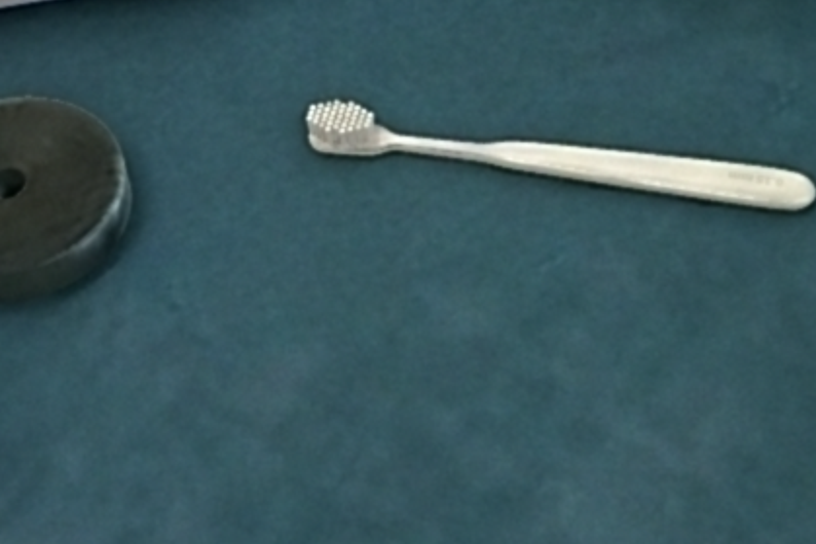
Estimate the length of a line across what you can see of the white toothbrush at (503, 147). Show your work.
True size ≈ 18.6 cm
Edge pixels: (308, 123), (813, 186)
Apparent size = √((813 − 308)² + (186 − 123)²) = 509 px
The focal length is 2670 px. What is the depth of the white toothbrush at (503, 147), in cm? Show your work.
Distance = focal length × true size / apparent size = 2670 × 18.6 / 509 = 97.6 cm
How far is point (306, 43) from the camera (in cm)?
103.8
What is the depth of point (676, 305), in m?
0.936
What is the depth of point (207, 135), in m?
1.011
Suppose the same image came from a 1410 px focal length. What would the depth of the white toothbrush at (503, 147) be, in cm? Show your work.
Distance = focal length × true size / apparent size = 1410 × 18.6 / 509 = 51.5 cm
